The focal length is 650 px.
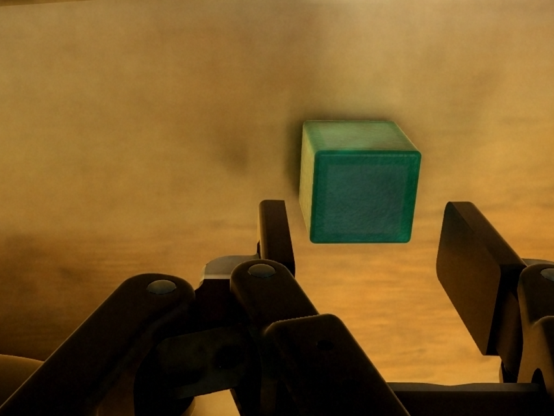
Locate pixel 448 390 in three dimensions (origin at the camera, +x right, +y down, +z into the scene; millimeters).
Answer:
(26, 27, 98)

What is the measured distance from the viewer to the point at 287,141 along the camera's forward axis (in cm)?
19.8

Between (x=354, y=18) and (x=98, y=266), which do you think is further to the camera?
(x=98, y=266)

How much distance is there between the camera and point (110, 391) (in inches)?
3.60

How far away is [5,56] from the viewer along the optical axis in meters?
0.181

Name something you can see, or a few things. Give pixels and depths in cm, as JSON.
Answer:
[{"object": "green block", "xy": [347, 183], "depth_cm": 17.3}]

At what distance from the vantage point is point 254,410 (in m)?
0.119

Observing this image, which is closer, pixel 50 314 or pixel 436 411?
pixel 436 411

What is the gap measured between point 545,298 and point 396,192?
0.210ft

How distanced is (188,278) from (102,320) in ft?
0.367

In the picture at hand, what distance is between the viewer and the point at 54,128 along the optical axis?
0.191 metres

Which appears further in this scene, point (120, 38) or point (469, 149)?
point (469, 149)

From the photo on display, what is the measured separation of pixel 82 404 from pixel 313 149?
0.338ft

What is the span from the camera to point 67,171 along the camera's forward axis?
197 millimetres

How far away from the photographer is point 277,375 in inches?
3.78

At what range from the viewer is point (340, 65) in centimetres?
19.0

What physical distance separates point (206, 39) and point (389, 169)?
64 millimetres

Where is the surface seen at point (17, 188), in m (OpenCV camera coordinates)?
(-0.080, -0.006, 0.198)
